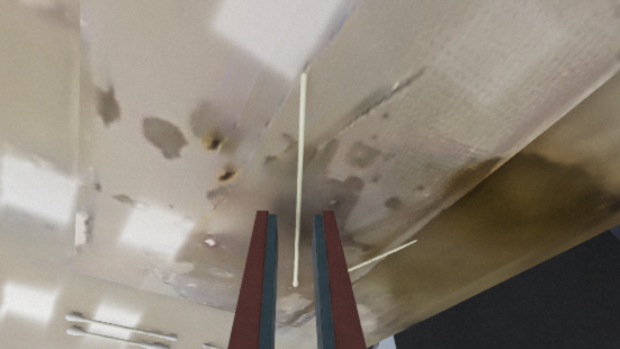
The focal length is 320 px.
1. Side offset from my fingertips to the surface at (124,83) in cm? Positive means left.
5.1
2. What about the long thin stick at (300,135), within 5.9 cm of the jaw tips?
yes
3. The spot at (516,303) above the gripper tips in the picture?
no
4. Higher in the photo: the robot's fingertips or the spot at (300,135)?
the spot at (300,135)
